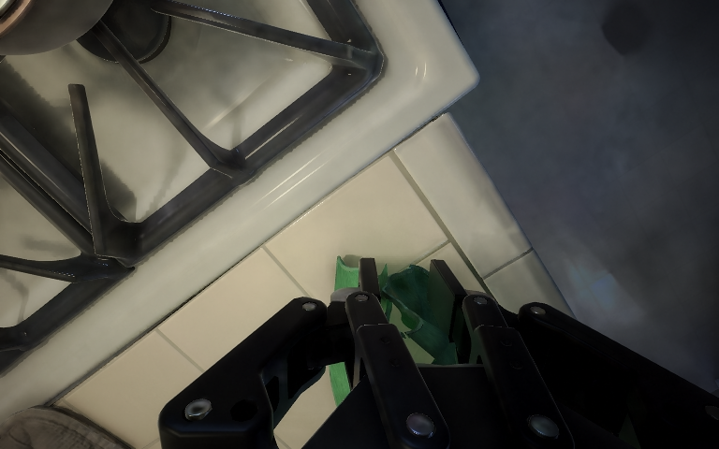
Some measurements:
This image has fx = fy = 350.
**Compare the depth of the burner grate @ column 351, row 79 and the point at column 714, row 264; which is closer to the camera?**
That would be the burner grate @ column 351, row 79.

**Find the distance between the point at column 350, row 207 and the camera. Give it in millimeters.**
The camera is 247 mm from the point at column 350, row 207.

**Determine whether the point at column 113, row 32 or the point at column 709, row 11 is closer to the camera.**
Going with the point at column 113, row 32.

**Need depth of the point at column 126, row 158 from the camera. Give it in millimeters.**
I'd say 267 mm.

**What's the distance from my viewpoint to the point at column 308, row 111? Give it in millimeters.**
Its depth is about 221 mm.

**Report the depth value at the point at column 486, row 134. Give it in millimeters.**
Looks like 1131 mm.

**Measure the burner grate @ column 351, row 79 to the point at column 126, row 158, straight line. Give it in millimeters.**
Estimated: 185 mm.

